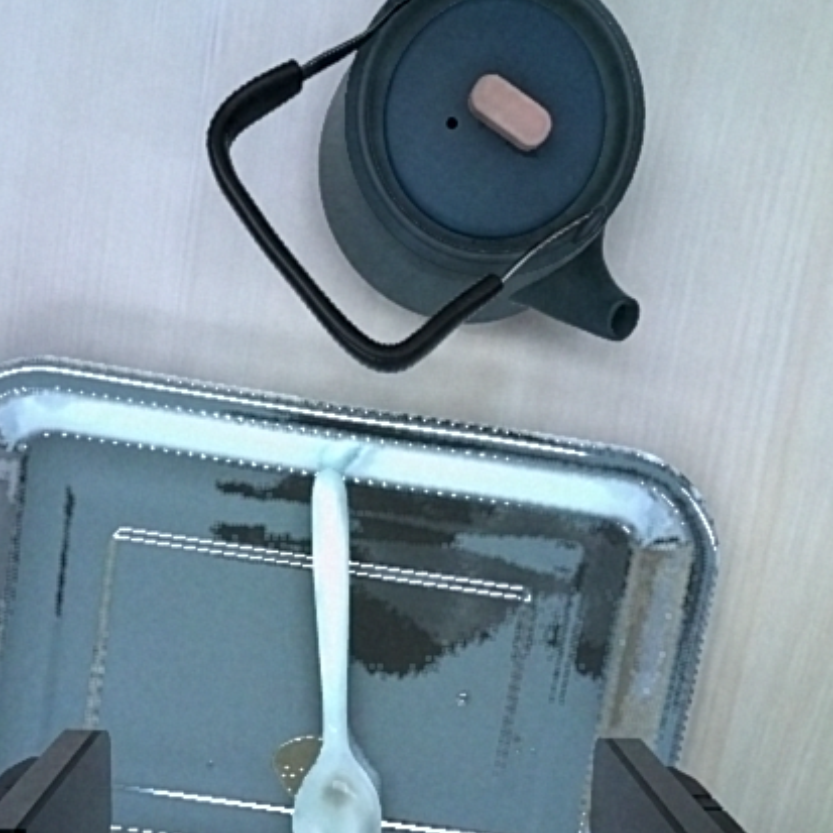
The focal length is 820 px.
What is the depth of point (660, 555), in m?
0.28
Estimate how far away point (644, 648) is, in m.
0.28
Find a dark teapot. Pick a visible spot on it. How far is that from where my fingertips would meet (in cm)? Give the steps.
Where the fingertips would meet: pixel (352, 770), depth ≈ 15.1 cm
Dark teapot: pixel (491, 281), depth ≈ 20.9 cm
Forward = object depth − fingertip depth = 20.9 − 15.1 = 5.8 cm
Right of the fingertips ≈ 3.5 cm
Down from the fingertips ≈ -10.7 cm
Straight-line distance = √(forward² + right² + down²) = √(5.8² + 3.5² + (-10.7)²) = 12.7 cm
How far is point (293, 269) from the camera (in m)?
0.20
